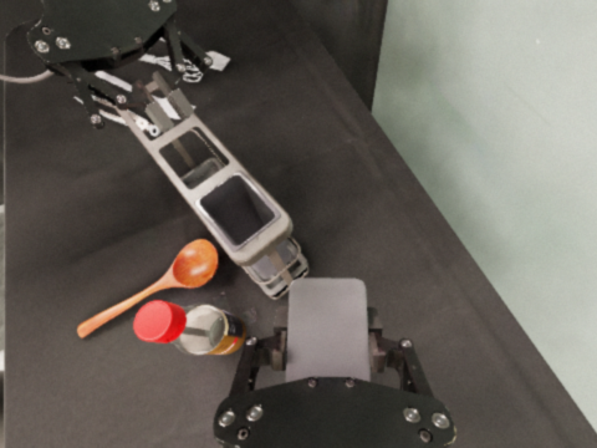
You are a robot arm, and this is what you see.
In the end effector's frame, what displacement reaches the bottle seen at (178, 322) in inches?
I can touch the bottle seen at (178, 322) with my fingertips by moving 4.3 in left, 1.2 in down and 1.3 in forward.
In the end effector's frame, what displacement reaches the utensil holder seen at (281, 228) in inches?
I can touch the utensil holder seen at (281, 228) with my fingertips by moving 1.4 in left, 1.0 in up and 3.3 in forward.
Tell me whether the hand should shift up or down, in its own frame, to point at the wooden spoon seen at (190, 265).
In the gripper's own frame, the vertical direction toward the wooden spoon seen at (190, 265) is down.
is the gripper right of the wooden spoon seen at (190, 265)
Yes
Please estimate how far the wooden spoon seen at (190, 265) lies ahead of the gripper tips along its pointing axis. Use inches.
Ignoring sideways offset, the wooden spoon seen at (190, 265) is ahead of the fingertips along the approach axis by 8.2 in.
